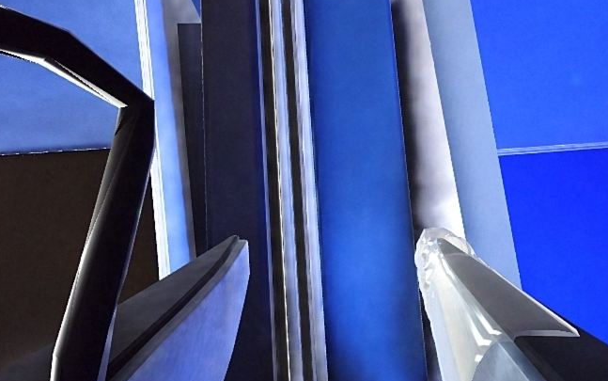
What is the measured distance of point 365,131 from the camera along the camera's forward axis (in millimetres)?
151

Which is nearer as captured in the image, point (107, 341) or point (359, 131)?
point (107, 341)

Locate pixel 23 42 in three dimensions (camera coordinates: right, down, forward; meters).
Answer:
(-0.024, -0.013, 0.033)

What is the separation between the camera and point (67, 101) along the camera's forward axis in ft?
1.15

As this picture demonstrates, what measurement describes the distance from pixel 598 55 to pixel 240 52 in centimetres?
35.8

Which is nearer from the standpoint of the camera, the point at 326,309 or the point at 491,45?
the point at 326,309

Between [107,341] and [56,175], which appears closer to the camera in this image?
[107,341]

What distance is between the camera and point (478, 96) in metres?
0.15

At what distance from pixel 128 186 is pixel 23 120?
45.1cm

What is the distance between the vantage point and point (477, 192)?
150 millimetres

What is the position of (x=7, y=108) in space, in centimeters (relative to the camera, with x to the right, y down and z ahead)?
(-26.6, -7.7, 36.0)

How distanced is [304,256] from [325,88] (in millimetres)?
69

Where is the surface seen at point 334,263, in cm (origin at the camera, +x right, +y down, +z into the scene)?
(1.3, 2.8, 14.9)

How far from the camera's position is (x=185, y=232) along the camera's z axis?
0.12m

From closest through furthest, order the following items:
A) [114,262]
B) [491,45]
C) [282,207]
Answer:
[114,262]
[282,207]
[491,45]

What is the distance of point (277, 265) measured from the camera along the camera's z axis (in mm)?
137

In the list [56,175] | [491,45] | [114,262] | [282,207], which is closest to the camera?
[114,262]

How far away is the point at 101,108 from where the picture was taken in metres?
0.37

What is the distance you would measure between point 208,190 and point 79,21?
178mm

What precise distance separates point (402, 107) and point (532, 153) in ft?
2.53

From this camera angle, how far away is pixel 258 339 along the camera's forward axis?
4.65 inches

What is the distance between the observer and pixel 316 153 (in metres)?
0.15

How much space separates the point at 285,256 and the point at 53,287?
0.53m
